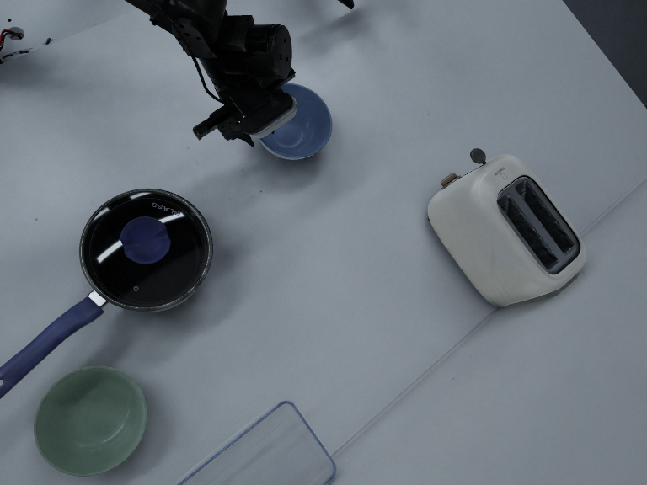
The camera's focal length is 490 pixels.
Input: How wide is the white toaster from the gripper's point of view?
(A) 55.5 centimeters
(B) 32.1 centimeters
(C) 18.5 centimeters
Output: C
Input: Please estimate how far the glass pot lid at pixel (145, 258) lies from the green bowl at pixel (86, 444).
(A) 58.3 centimeters
(B) 27.3 centimeters
Output: B
Input: What's the actual width of the glass pot lid?
(A) 8.9 centimeters
(B) 2.5 centimeters
(C) 4.7 centimeters
(D) 17.0 centimeters
Output: D
